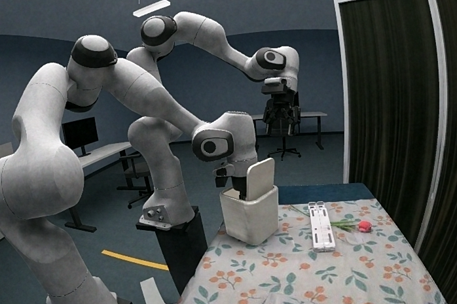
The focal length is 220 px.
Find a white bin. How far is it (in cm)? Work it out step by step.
Position in the image: (262, 204)
Endpoints: (221, 207), (278, 199)
Size in pixels = √((278 − 221)² + (207 − 199)²) = 58 px
Physical size ≈ 17.1 cm
Depth = focal length × physical size ÷ size in pixels = 220 × 17.1 ÷ 58 = 64.9 cm
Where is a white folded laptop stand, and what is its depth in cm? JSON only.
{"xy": [323, 236], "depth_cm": 59.5}
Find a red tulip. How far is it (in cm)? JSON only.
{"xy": [365, 226], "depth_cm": 59.9}
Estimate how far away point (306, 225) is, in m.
0.69
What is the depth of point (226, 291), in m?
0.45
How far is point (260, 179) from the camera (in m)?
0.60
